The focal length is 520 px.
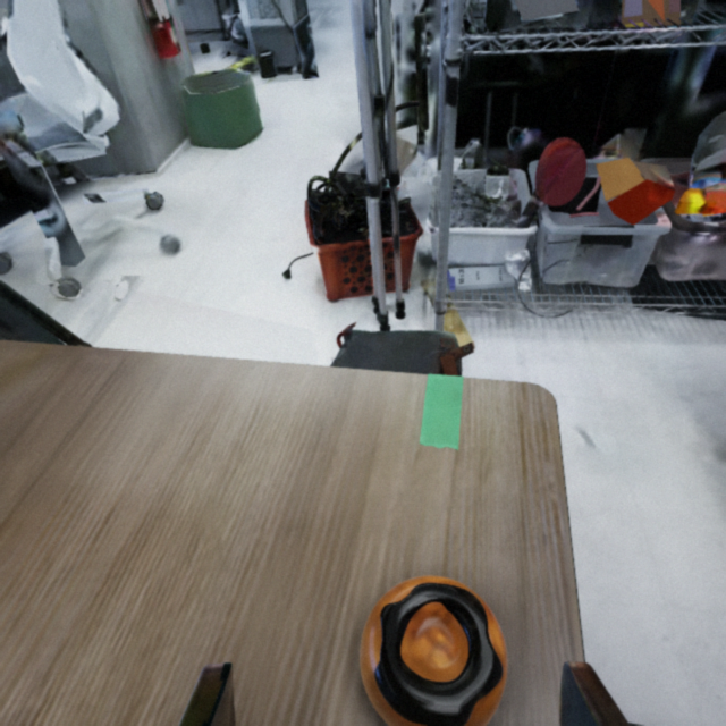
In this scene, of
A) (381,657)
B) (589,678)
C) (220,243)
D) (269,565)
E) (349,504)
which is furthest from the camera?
(220,243)

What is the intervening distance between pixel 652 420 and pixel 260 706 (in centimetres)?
120.3

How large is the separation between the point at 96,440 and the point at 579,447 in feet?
3.46

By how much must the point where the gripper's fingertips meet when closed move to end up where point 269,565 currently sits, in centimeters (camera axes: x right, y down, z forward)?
(-5.6, 1.5, 11.0)

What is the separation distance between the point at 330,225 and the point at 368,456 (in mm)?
1294

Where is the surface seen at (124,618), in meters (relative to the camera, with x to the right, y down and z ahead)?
(-0.113, 0.121, 0.245)

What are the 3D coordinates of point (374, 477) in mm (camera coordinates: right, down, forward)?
(7, 64, 293)

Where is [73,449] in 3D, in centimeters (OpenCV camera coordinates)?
(-18.0, 5.4, 32.2)

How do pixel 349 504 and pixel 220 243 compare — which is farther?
pixel 220 243

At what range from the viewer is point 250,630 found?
0.778ft

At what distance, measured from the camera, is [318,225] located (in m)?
1.45

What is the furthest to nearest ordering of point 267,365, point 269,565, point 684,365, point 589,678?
point 684,365, point 267,365, point 269,565, point 589,678

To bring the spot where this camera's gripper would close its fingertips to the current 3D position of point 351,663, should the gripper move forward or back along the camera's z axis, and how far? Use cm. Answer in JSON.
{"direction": "forward", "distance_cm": 7.5}

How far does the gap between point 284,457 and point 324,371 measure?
74 millimetres

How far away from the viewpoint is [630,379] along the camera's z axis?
1283 millimetres

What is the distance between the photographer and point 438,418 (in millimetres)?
321

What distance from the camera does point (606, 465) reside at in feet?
3.64

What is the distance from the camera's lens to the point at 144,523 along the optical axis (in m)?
0.28

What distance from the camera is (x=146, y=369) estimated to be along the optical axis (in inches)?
14.63

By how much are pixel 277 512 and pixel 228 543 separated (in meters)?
0.03

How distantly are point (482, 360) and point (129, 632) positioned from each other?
3.977ft

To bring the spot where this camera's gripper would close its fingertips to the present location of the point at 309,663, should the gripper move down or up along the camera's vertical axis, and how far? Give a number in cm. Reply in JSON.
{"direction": "down", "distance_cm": 4.4}

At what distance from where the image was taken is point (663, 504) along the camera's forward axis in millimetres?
1035

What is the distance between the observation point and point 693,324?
1412 millimetres

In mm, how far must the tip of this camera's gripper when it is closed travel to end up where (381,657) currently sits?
57

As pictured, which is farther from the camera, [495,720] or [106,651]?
[106,651]

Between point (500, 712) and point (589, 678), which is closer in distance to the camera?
point (589, 678)
